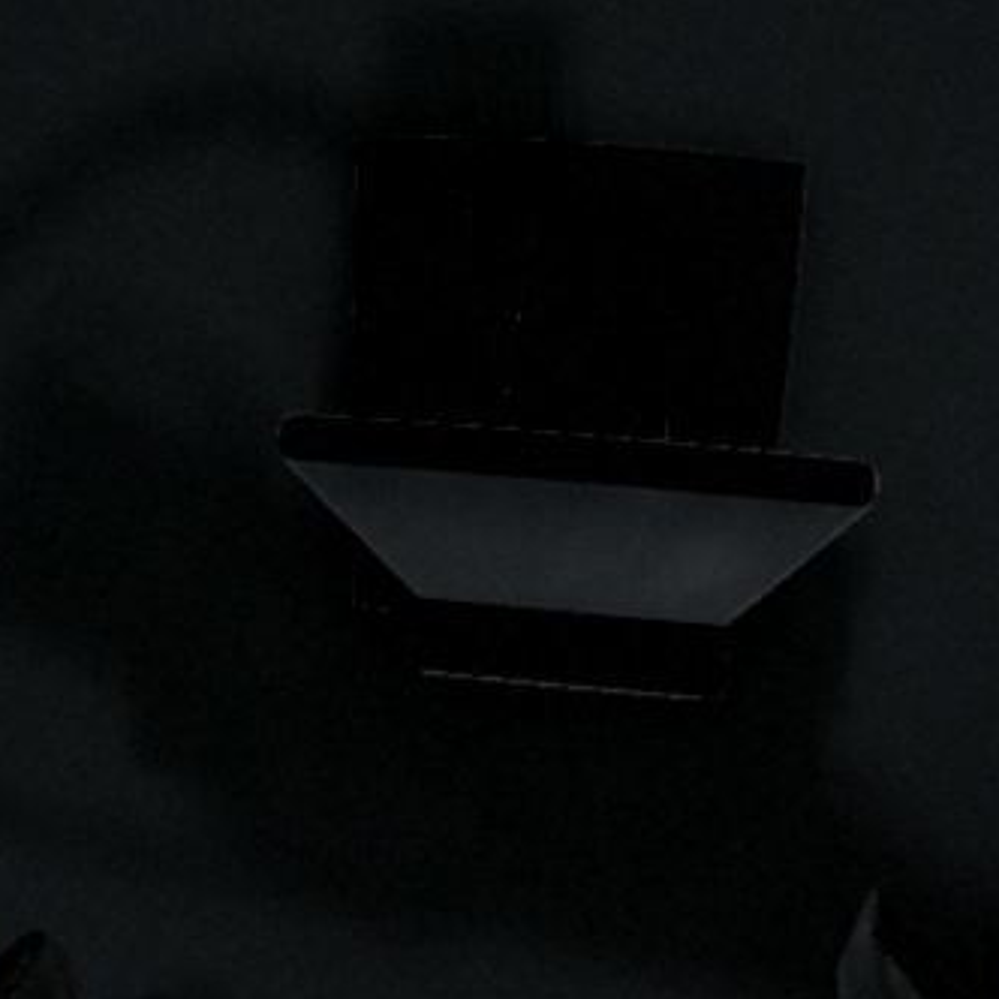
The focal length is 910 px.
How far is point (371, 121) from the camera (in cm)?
14.3
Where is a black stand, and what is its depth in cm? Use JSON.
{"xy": [519, 467], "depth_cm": 8.0}
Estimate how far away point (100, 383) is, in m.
0.165
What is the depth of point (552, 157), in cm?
13.7
